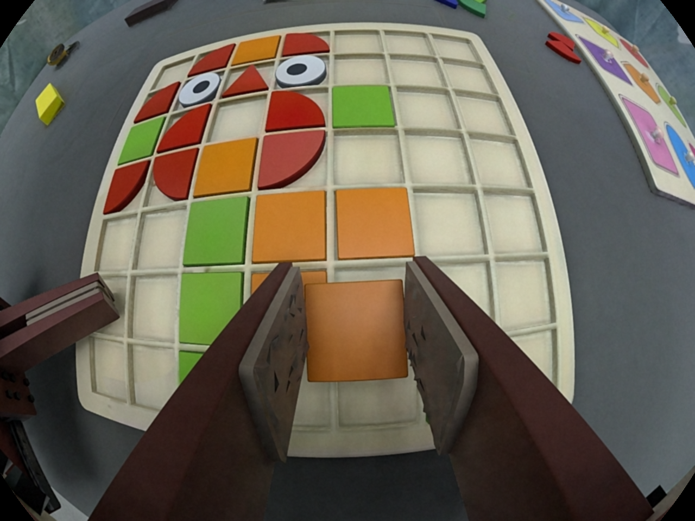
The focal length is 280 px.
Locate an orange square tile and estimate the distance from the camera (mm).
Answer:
(370, 323), 70 mm

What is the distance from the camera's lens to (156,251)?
100 mm

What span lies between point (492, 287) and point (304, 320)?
0.217 ft

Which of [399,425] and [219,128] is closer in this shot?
[399,425]

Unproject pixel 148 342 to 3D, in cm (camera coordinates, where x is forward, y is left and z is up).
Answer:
(8.7, 7.8, -3.2)

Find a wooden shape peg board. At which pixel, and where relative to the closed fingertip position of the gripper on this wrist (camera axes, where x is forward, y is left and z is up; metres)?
[654,176], offset (0.032, -0.212, 0.069)

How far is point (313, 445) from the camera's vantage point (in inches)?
3.09

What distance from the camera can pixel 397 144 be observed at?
0.11 metres

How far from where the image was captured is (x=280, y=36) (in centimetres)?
12.6

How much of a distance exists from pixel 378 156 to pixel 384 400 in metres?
0.09

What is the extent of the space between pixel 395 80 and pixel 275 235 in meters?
0.10

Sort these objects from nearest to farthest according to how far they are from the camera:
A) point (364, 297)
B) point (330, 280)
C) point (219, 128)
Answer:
point (364, 297) < point (330, 280) < point (219, 128)

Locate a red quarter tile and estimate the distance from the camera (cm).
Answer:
(299,152), 10.3 cm

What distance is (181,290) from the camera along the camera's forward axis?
0.09m

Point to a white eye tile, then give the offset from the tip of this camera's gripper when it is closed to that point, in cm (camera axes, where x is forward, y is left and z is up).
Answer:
(305,65), offset (4.5, 2.3, 10.9)

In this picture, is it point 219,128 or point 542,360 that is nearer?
point 542,360

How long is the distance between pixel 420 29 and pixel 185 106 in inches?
5.67

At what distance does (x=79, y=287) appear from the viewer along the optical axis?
0.07 metres

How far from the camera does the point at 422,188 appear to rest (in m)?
0.10

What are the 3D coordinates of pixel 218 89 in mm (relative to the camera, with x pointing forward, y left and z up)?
(117, 67, 89)

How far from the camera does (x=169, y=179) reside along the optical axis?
102 millimetres
